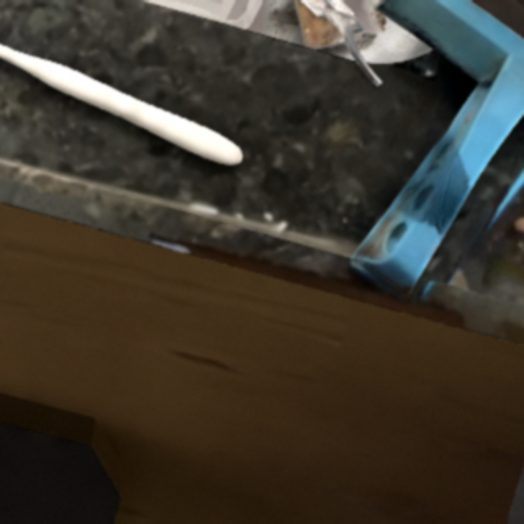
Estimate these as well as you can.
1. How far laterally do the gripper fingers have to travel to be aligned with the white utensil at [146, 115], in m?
0.013 m right.
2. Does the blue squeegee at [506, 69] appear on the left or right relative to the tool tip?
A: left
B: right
B
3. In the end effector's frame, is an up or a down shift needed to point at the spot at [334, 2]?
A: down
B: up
A
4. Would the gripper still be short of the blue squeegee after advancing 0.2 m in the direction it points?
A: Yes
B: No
A
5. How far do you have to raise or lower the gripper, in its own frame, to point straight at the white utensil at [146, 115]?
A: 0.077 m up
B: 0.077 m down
B
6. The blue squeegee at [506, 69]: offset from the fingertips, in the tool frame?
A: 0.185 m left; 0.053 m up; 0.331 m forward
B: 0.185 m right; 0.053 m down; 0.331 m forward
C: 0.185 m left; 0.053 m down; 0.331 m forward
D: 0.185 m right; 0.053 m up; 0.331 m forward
B
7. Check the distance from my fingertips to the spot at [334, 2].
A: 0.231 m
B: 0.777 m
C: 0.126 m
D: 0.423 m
D
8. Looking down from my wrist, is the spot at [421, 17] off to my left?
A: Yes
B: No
B
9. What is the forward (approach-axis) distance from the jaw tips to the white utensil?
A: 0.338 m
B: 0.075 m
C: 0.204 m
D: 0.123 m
A
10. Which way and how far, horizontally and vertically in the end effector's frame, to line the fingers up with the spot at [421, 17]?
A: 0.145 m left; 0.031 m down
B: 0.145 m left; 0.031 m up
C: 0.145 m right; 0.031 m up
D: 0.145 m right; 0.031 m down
D
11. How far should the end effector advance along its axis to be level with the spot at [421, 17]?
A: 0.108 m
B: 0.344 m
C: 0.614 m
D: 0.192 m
B
